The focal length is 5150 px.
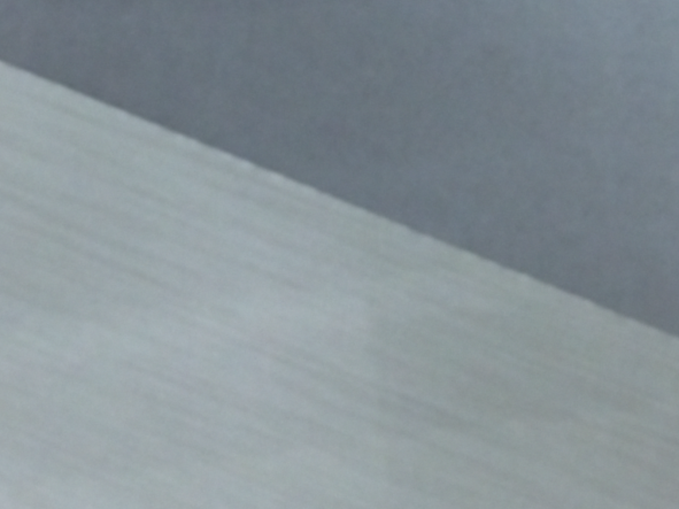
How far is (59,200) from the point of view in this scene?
76.8 centimetres

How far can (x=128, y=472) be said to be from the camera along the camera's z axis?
76.2 centimetres

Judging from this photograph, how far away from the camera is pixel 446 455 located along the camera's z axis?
76.6 cm

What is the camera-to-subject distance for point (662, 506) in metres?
0.77

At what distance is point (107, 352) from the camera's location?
30.10 inches

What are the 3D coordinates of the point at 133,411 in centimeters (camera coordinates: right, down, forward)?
(-3.1, 2.3, 76.3)

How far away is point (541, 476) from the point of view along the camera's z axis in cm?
76.7

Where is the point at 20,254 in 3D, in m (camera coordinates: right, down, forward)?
(-0.048, 0.000, 0.766)

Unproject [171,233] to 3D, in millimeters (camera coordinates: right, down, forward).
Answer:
(-25, -3, 769)

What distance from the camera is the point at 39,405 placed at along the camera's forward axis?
762 millimetres

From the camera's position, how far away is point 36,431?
76.2 cm

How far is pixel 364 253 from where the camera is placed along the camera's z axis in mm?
770

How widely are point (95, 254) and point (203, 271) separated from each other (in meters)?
0.02
